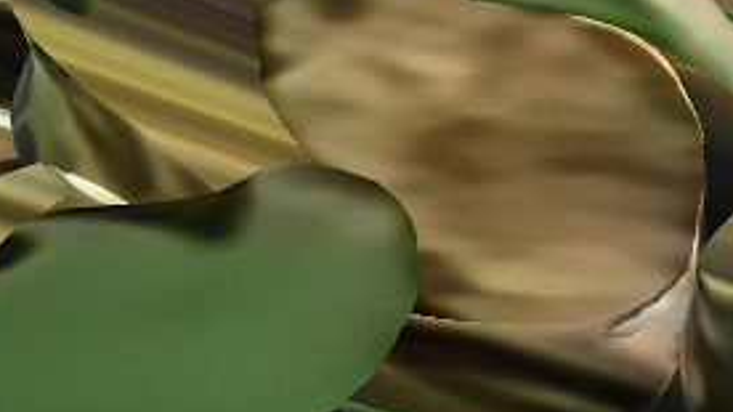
> Which of the point at 529,187 and the point at 126,378 is at the front, depth-wise? Reply in plain English.
Of the two, the point at 529,187 and the point at 126,378, the one nearest the camera is the point at 126,378.
> The point at 606,134 and the point at 484,400: which is further from the camera? Reply in plain English.
Comparing how far the point at 606,134 and the point at 484,400 are from the camera, the farther is the point at 606,134.
> Let me know the depth of the point at 176,155. Reply in plain English.
The estimated depth of the point at 176,155 from the camera is 31.4cm.
> Give me the range from the camera to the point at 564,296. Reply in plain English.
The scene depth at the point at 564,296 is 33.2cm.
> distance camera the point at 487,336
Reply in plain English.
The distance from the camera to the point at 487,336 is 31.1cm.
> What distance separates the point at 126,378 from the point at 176,155? Reply in plain English.
The distance of the point at 126,378 from the point at 176,155 is about 9.8cm.
